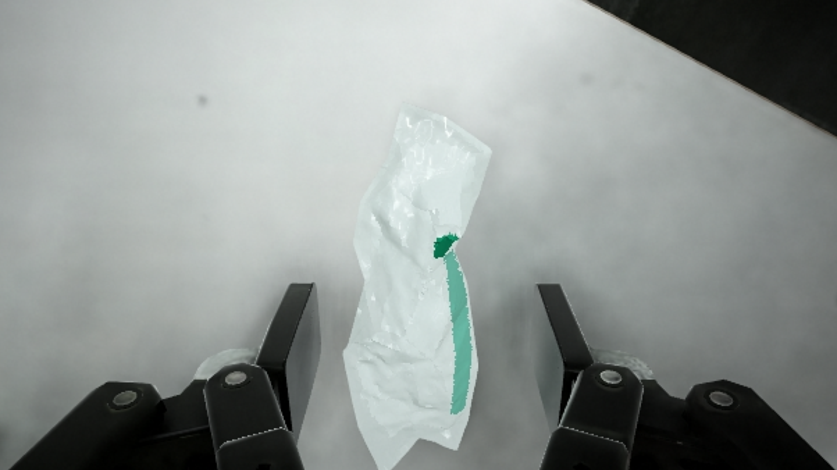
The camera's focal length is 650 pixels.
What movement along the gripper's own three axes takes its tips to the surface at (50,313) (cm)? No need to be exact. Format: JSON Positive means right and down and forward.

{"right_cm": -10, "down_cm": 1, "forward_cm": 1}

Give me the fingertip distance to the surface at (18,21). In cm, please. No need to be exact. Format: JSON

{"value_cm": 12}

